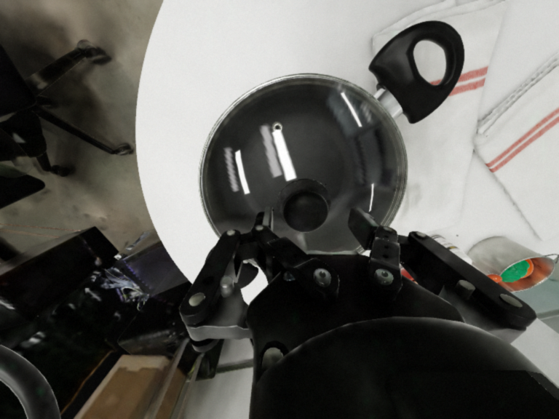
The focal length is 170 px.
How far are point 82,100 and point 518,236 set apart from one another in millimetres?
1669

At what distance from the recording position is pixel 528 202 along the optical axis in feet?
1.062

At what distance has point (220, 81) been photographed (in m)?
0.249

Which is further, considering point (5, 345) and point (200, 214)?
point (5, 345)

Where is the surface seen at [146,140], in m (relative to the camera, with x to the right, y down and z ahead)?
(-0.220, -0.114, 0.284)

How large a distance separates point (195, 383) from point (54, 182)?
1.419 meters

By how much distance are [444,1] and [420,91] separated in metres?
0.168

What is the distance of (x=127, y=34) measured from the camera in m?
0.744

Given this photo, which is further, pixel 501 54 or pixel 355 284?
pixel 501 54

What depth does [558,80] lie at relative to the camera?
0.240 meters

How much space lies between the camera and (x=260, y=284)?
42.8 centimetres

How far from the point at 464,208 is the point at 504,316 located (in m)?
0.389

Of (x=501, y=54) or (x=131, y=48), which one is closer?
(x=501, y=54)

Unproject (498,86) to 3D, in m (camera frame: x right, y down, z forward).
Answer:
(0.322, -0.181, 0.252)

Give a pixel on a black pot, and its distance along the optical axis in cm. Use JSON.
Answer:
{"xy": [416, 102], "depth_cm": 16.8}

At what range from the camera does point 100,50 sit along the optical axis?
767 millimetres

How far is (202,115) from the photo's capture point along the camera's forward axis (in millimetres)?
268

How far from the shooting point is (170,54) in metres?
0.236

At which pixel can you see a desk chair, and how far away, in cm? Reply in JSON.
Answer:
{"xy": [20, 137], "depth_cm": 68.7}
